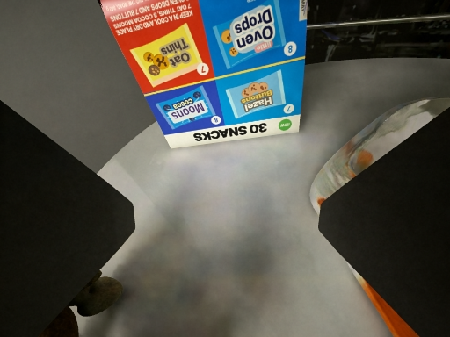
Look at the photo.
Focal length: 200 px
how far is the spot at [185, 45] in front of gripper along the direction its pointing -> 21.2 centimeters
How far off is the spot at [198, 268] from the hand's fingertips? -> 16.5 centimeters
Please find the distance between the spot at [174, 94] and the gripper's fingertips. -> 27.1 centimeters
For a straight-on approach to the spot at [185, 45], what lateral and vertical repositioning does the gripper need first? -> left: 5.2 centimeters, up: 13.3 centimeters
